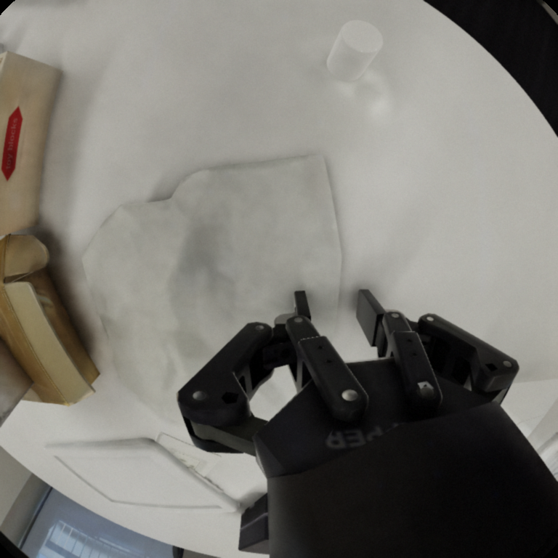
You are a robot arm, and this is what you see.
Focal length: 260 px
Q: Check whether the distance from the camera to the white plastic lid at (177,486) exceeds 20 centimeters. (Y/N)
A: Y
Q: Find the depth of the brown cardboard box at (40,305). I need it in cm. Tell me briefly.
A: 12.4 centimeters, roughly.
Q: Let me know the depth of the surface at (1,216). I need it in cm. Tell me briefly.
A: About 10.9 centimeters.
Q: Work out how far the surface at (496,390) is from the camera's viewpoint. I need it in cm. Tell me briefly.
A: Around 7.5 centimeters.
Q: Taking depth into account, what's the distance between the surface at (309,414) and the brown cardboard box at (40,305)? I need it in cm. Tell me briefly.
A: They're about 17.7 centimeters apart.
Q: If I'm looking through this camera, how far away is the surface at (118,336)? I need it in cm. Tell me briefly.
A: The surface at (118,336) sits about 18.5 centimeters away.
Q: I'm wondering how far the white plastic lid at (177,486) is from the surface at (185,86). I need it in cm. Tell me briefly.
A: Estimated: 43.7 centimeters.
